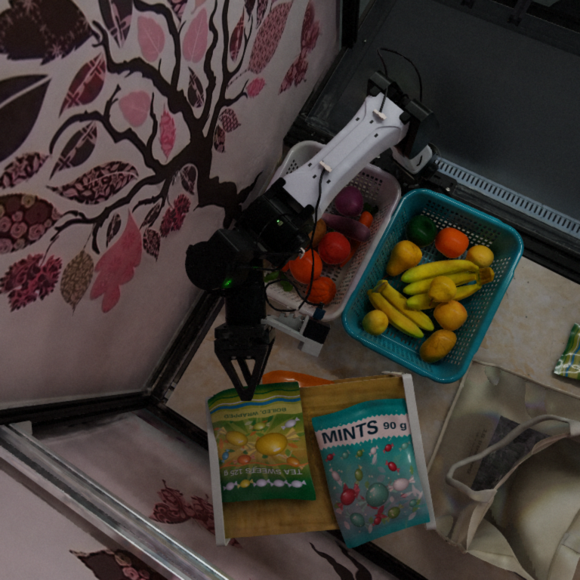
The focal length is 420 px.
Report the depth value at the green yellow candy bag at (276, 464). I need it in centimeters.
The range from the camera to the green yellow candy bag at (276, 464) is 58.1 cm.

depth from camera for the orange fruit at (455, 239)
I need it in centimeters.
Judging by eye, the orange fruit at (455, 239) is 89.5 cm from the camera.

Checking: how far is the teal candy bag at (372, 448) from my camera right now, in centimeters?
Along the camera's viewing axis, the teal candy bag at (372, 448) is 56.5 cm out.

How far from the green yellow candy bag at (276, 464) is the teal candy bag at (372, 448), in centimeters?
The teal candy bag at (372, 448) and the green yellow candy bag at (276, 464) are 13.3 cm apart.

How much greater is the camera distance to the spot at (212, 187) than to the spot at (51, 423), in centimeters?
The spot at (212, 187) is farther from the camera than the spot at (51, 423) by 16.2 cm.

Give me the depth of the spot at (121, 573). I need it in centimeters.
From where the picture was taken, the spot at (121, 573) is about 49.7 cm away.

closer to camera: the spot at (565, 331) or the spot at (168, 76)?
Of the spot at (565, 331) and the spot at (168, 76), the lower depth value goes to the spot at (168, 76).

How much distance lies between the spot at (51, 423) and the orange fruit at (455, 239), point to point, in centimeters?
distance from the spot at (51, 423) to the orange fruit at (455, 239) is roughly 83.1 cm

